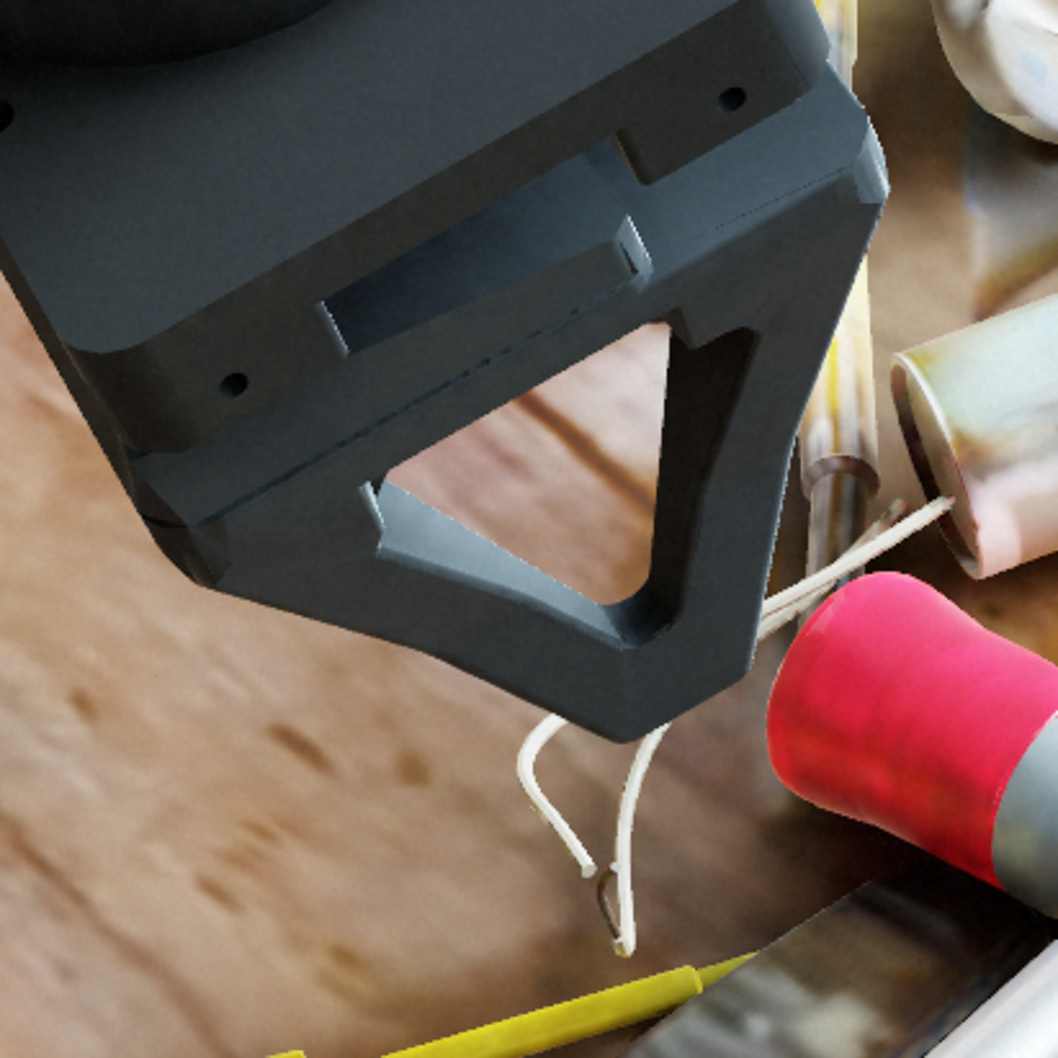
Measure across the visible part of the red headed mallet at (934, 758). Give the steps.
Actual span ≈ 2.3 cm
Edges: (897, 836), (994, 633)
Span in pixels = √((994 - 897)² + (836 - 633)²) = 225 px
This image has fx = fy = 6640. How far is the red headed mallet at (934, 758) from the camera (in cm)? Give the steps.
Depth = focal length · actual span / span in pixels = 6640 · 2.3 / 225 = 67.9 cm
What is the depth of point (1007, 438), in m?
0.702
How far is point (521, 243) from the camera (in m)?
0.537
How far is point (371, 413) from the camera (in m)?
0.537
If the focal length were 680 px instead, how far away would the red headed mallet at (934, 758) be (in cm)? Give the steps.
Depth = focal length · actual span / span in pixels = 680 · 2.3 / 225 = 7.0 cm
